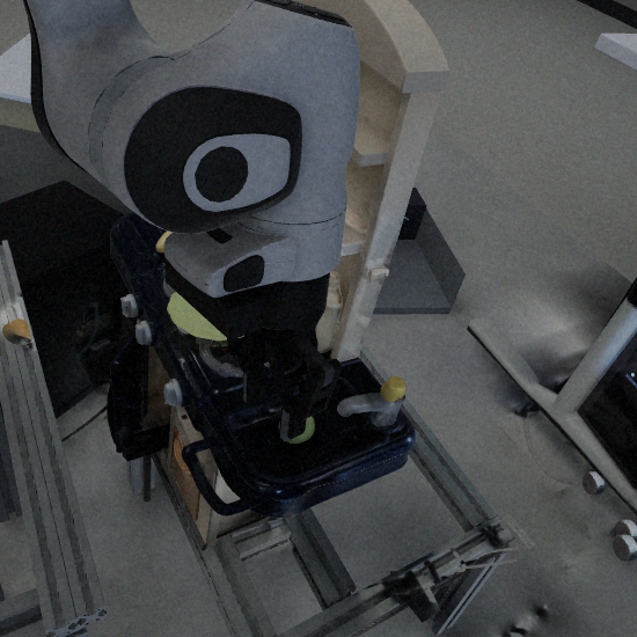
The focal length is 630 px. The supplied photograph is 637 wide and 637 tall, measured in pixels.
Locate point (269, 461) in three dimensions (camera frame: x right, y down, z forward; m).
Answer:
(-0.048, 0.138, 0.611)

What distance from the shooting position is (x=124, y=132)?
0.335 metres

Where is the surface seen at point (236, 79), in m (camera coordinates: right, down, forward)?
(-0.046, -0.134, 0.353)

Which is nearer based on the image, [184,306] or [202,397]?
[202,397]

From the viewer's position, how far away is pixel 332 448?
2.085 ft

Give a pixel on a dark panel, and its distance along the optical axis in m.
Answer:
(124, 407), 0.772 m

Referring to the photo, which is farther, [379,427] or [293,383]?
[379,427]

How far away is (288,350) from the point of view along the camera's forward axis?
504 mm

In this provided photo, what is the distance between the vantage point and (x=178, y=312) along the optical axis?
2.238 ft

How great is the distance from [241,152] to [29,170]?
3.847 feet

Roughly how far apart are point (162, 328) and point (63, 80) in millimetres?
338

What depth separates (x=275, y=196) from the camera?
1.252 feet

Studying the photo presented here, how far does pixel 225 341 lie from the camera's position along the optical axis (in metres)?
0.679

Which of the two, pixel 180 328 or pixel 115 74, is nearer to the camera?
pixel 115 74

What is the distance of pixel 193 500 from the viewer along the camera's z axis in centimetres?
74.3

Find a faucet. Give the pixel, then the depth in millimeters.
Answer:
(387, 394), 607 millimeters

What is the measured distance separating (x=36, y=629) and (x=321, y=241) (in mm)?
338

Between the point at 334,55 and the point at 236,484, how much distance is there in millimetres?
391

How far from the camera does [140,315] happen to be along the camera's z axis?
2.368ft
